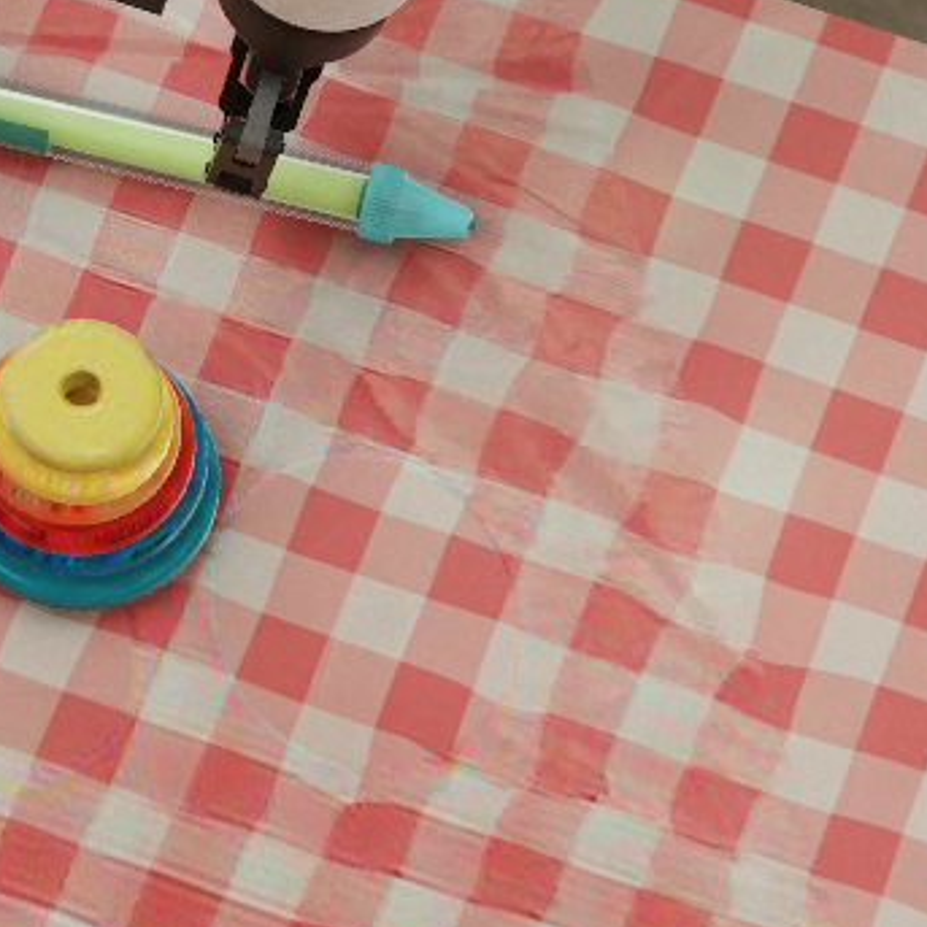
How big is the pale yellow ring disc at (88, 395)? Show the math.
Real size: about 6.9 cm
Endpoints: (0, 395), (164, 395)
Apparent size = 164 - 0 = 164 px
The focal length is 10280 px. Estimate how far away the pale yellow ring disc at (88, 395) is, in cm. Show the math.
Depth = focal length * real size / apparent size = 10280 * 6.9 / 164 = 432.5 cm
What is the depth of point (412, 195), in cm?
438.0
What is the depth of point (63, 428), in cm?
427.0
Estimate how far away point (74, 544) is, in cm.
430.0
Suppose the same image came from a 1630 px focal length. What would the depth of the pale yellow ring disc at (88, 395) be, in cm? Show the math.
Depth = focal length * real size / apparent size = 1630 * 6.9 / 164 = 68.6 cm
